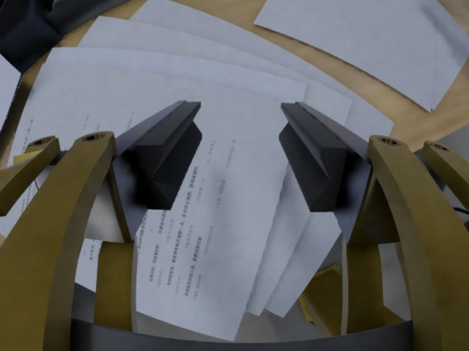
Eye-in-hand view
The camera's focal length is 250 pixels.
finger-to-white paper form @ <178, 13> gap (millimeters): 182
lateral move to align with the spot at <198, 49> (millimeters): left by 39
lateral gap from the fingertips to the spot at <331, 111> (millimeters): right by 80
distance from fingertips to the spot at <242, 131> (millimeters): 72
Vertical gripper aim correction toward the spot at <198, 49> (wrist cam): up
